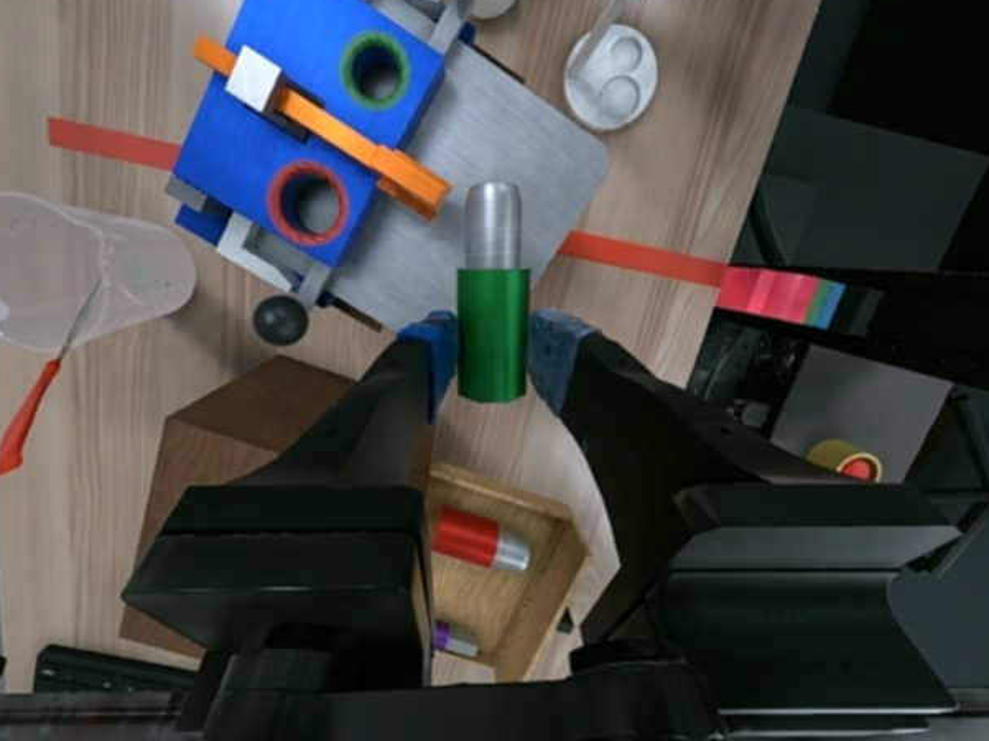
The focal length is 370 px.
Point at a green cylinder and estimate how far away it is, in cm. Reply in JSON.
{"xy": [481, 354], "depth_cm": 10.8}
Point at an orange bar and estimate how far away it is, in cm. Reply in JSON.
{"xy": [392, 165], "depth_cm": 12.6}
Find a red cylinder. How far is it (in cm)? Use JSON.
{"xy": [455, 534], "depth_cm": 23.3}
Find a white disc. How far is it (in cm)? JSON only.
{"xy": [594, 66], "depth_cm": 26.1}
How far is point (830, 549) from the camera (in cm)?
4.4
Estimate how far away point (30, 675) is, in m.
0.39
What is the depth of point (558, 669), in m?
0.39
